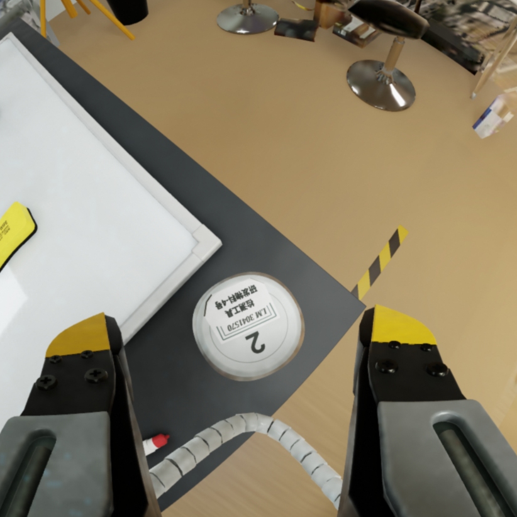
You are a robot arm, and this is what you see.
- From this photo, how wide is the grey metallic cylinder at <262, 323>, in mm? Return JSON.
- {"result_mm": 49}
